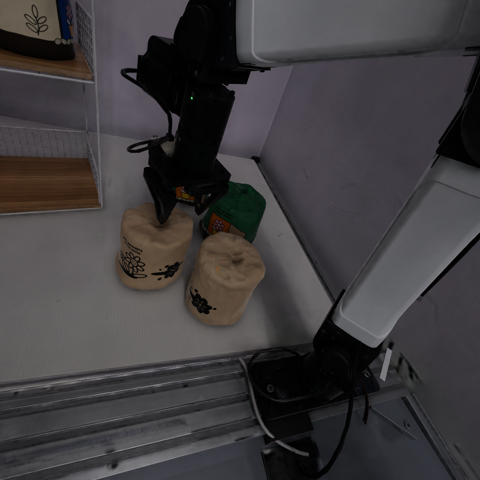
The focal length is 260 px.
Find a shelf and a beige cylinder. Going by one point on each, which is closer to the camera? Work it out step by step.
Shelf: pixel (40, 184), depth ≈ 53.6 cm
Beige cylinder: pixel (143, 266), depth ≈ 39.4 cm
Depths: 39.4 < 53.6
Answer: beige cylinder
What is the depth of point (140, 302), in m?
0.426
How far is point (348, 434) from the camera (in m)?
0.374
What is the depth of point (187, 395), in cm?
33.7
